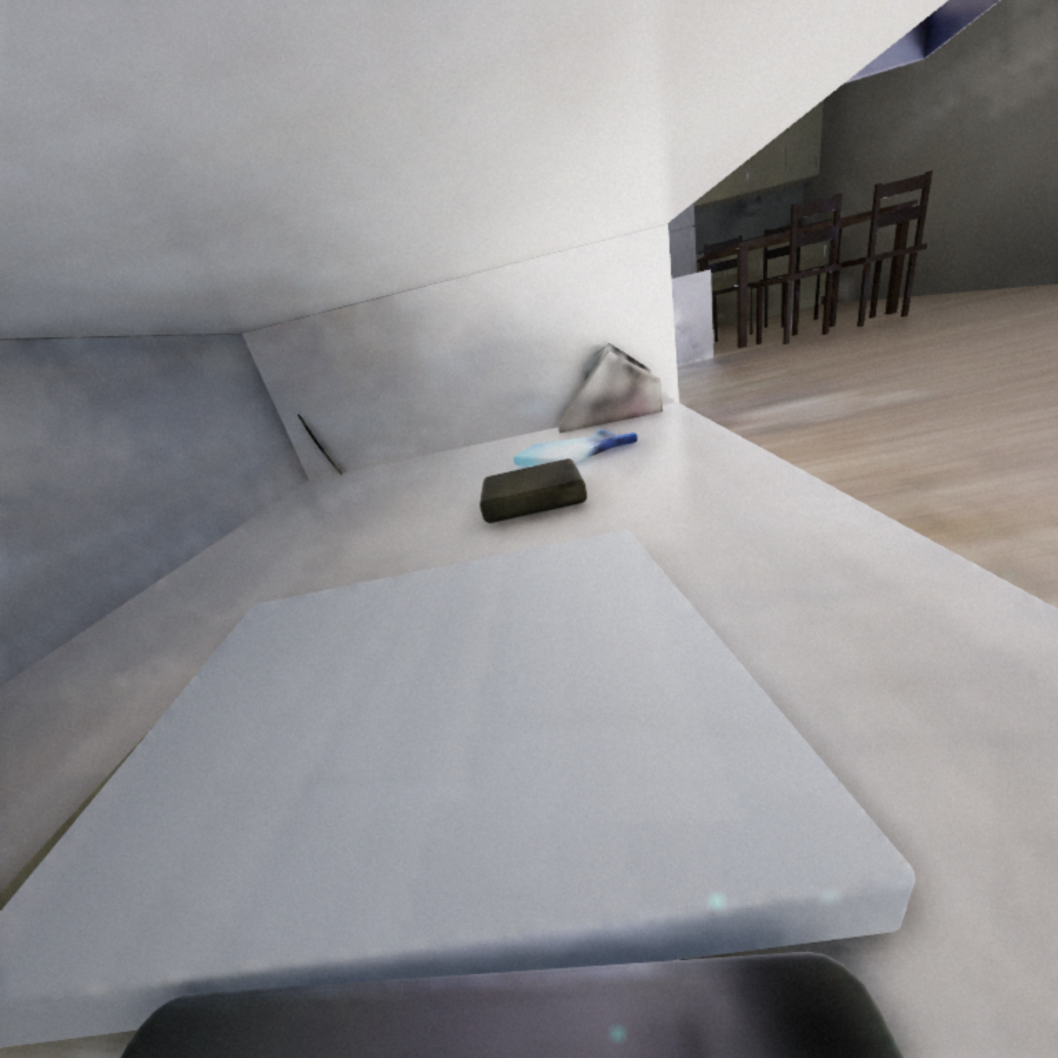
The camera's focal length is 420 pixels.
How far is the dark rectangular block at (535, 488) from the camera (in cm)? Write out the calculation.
Actual size ≈ 6.7 cm
Opposite edges: (479, 501), (582, 479)
Size in pixels = √((582 - 479)² + (501 - 479)²) = 105 px
Depth = focal length × actual size / size in pixels = 420 × 6.7 / 105 = 26.8 cm
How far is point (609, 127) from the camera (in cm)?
16.0
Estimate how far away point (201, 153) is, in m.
0.12
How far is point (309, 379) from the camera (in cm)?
47.2
